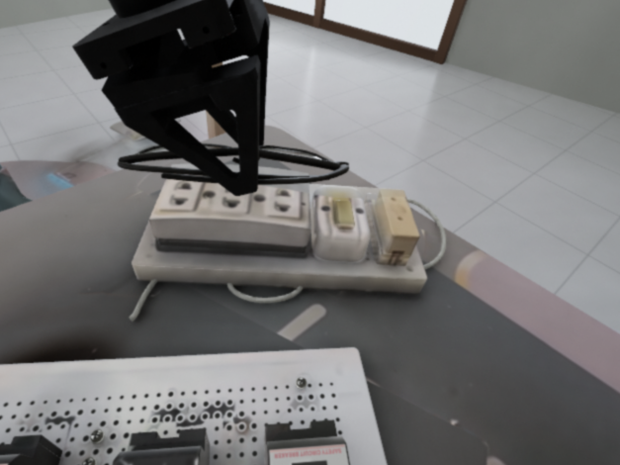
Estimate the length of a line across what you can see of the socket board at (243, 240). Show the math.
True size: about 18.8 cm
Edges: (136, 251), (416, 224)
Apparent size = sqrt((416 - 136)^2 + (251 - 224)^2) = 281 px
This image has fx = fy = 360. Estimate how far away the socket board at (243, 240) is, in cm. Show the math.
Distance = focal length * true size / apparent size = 360 * 18.8 / 281 = 24.1 cm
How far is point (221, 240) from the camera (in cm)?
24.2
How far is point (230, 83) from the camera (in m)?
0.150
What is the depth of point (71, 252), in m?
0.261
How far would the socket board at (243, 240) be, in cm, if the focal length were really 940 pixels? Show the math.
Distance = focal length * true size / apparent size = 940 * 18.8 / 281 = 62.9 cm
